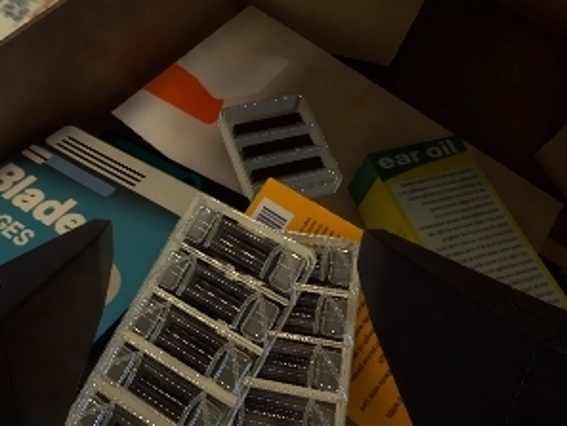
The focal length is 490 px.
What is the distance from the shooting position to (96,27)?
0.595 ft

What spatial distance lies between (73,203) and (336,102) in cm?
14.6

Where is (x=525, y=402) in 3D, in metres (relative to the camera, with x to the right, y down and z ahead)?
(0.029, 0.024, 0.068)

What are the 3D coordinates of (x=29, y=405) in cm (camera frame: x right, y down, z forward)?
(-3.7, 2.8, 6.4)

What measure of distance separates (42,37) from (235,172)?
9.9cm

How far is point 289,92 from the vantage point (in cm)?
25.3

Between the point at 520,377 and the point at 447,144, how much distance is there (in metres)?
0.168

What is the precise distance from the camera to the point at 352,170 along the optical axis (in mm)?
238

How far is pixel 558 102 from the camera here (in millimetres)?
305

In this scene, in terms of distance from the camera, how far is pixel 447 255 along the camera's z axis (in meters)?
0.197

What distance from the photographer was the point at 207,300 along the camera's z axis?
12.9 cm

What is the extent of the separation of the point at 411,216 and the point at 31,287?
6.33 inches

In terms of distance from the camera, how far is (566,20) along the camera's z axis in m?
0.298

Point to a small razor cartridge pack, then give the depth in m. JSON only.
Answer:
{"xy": [283, 153], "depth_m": 0.223}

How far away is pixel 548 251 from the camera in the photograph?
0.960 feet
